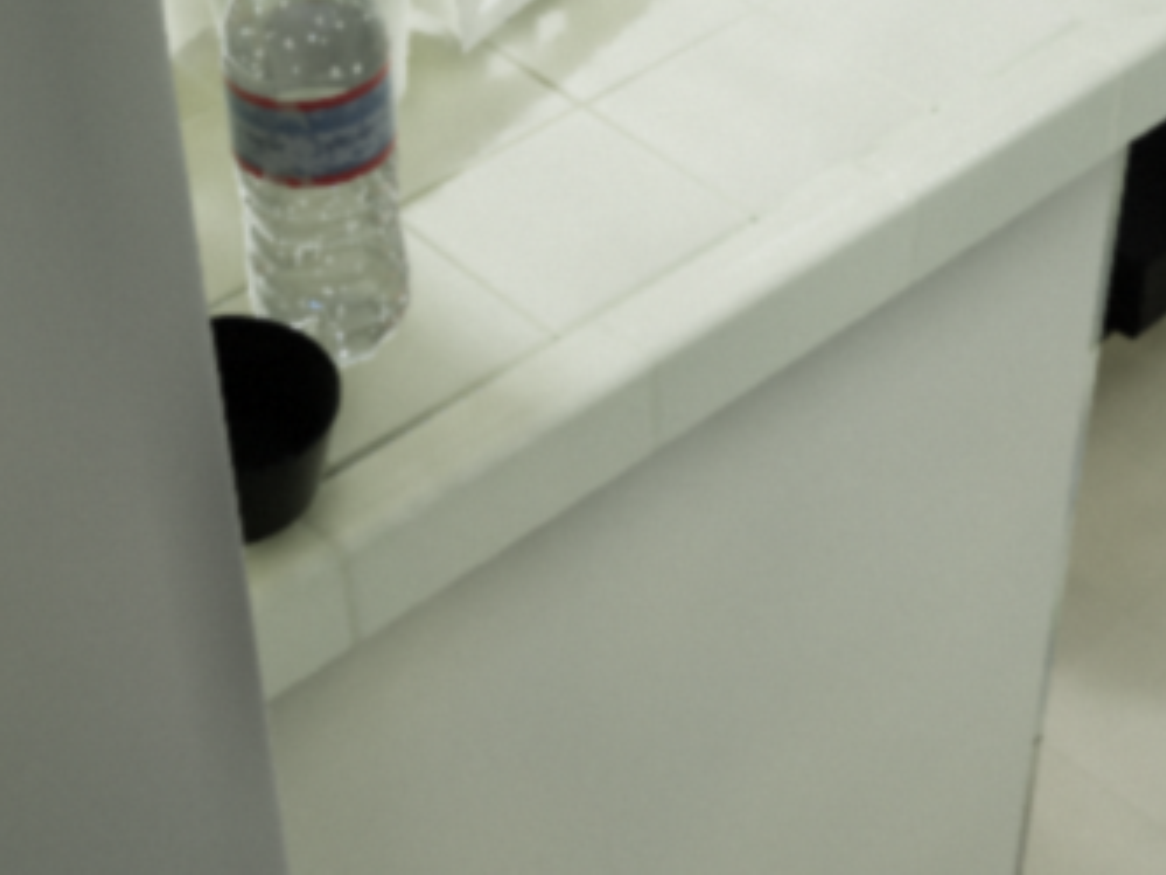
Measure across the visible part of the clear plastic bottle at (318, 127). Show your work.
Real size ≈ 6.3 cm
Edges: (228, 136), (399, 119)
Size in the image = √((399 − 228)² + (136 − 119)²) = 172 px
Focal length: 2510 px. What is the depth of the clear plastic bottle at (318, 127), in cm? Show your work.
Distance = focal length × real size / size in the image = 2510 × 6.3 / 172 = 91.9 cm
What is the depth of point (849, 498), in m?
1.19
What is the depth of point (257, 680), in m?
0.69
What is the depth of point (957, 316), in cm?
117.6
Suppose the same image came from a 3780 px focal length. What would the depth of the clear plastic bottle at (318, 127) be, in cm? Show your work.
Distance = focal length × real size / size in the image = 3780 × 6.3 / 172 = 138.5 cm
